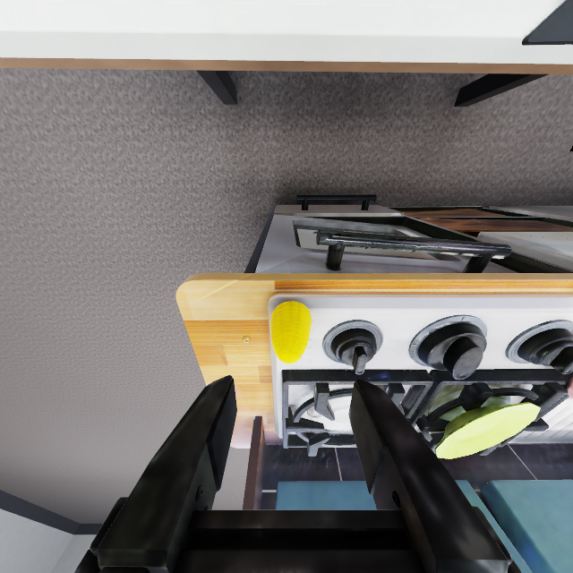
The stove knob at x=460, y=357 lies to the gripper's right.
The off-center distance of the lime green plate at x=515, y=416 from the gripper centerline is 21.0 cm to the right.
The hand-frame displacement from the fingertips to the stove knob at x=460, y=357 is 12.3 cm to the right, 1.4 cm down and 4.3 cm forward.
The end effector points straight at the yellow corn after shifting 0.2 cm to the left and 0.9 cm up.
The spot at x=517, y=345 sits 20.0 cm from the gripper's fingertips.
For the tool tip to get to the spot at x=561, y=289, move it 21.2 cm to the right, 2.9 cm up and 6.9 cm forward.
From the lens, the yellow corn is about 10.8 cm away.
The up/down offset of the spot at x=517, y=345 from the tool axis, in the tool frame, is 1.8 cm down.
